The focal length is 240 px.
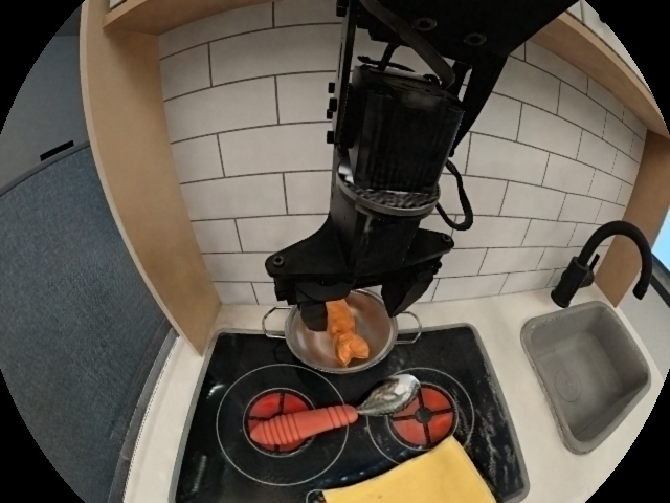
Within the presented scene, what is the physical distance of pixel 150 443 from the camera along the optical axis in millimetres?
119

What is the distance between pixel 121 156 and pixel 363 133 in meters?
0.155

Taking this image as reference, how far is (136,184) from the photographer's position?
0.410 ft

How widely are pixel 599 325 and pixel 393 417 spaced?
391mm

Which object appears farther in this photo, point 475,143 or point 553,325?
point 553,325

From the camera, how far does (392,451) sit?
0.438 feet

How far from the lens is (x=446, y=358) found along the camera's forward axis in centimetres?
19.7

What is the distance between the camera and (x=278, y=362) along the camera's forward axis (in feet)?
0.661

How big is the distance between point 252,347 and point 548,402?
0.974 feet

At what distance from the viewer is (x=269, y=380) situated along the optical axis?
0.185m

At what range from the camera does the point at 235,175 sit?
7.00 inches

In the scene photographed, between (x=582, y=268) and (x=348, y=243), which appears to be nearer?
(x=348, y=243)

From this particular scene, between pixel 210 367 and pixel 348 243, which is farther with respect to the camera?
pixel 210 367

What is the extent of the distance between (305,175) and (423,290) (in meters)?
0.119

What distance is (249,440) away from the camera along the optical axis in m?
0.139

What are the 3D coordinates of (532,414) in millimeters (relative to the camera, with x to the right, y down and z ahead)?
(179, 148, 134)

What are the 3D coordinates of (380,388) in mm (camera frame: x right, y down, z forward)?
(37, 110, 174)
